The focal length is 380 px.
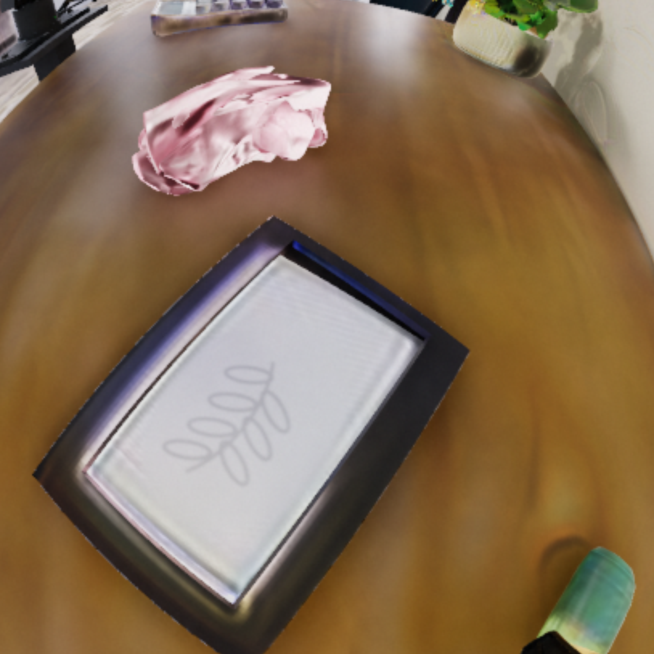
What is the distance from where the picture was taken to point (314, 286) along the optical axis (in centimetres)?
15.6

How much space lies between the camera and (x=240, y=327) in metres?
0.14

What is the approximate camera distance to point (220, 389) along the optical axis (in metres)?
0.13

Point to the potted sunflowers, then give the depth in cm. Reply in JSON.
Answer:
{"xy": [508, 47], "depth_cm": 32.5}

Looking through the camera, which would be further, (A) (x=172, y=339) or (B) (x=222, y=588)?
(A) (x=172, y=339)

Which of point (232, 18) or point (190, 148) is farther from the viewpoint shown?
point (232, 18)

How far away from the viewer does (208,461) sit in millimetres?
119

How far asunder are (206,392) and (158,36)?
0.44 metres

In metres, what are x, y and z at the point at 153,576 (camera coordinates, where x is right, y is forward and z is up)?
(-0.059, 0.095, -0.080)

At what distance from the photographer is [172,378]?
13.1 centimetres

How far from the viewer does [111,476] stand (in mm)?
112

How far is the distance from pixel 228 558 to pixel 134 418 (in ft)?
0.20

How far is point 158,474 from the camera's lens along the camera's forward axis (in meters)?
0.11

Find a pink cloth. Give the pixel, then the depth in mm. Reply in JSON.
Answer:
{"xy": [177, 153], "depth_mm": 179}

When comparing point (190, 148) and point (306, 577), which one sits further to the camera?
point (190, 148)

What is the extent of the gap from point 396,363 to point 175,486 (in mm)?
94

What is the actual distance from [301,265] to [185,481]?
3.94 inches

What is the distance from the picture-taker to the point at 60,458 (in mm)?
109

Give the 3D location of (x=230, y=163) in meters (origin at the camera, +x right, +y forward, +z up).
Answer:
(-0.056, 0.203, 0.098)
